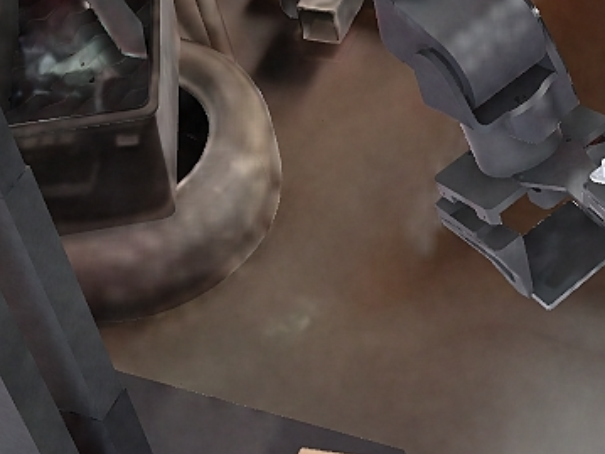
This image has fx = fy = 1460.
Q: Please report the distance between the lens and pixel 334,107.
(1) 277cm (2) 129cm
A: 1
Q: How far from the black box at pixel 103,161 is pixel 334,107?
(1) 15cm (2) 7cm (3) 31cm (4) 65cm
A: 4
Q: Looking at this photo, would you say pixel 356,449 is nearer to the camera than pixel 430,362?
(1) Yes (2) No
A: 1
Q: Say how far pixel 545,453 is from pixel 430,362.
(1) 45cm (2) 139cm (3) 25cm (4) 79cm
A: 3
